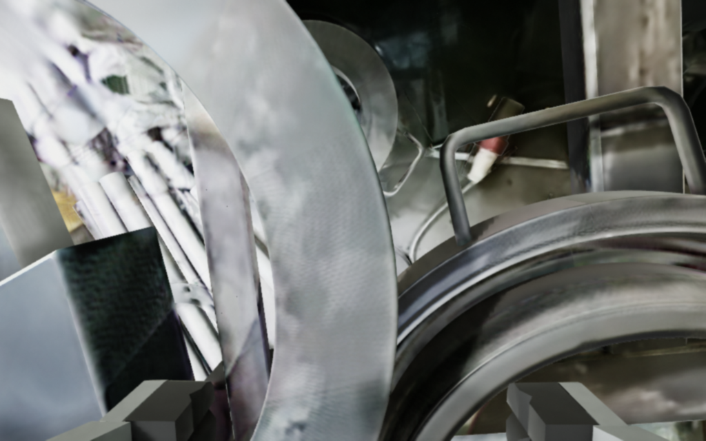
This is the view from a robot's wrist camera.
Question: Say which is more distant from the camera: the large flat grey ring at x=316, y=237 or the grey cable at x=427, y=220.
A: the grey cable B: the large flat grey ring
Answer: A

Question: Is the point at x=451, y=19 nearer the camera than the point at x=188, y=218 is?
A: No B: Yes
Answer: B

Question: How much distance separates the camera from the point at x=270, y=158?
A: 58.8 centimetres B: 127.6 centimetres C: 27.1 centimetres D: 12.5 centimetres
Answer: D

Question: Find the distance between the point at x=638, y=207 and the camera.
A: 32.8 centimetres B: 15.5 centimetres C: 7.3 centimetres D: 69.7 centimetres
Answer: B

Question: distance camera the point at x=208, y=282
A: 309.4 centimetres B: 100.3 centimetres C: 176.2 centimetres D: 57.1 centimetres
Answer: B

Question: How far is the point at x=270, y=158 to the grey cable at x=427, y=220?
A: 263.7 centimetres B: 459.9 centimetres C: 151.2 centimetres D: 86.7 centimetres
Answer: D

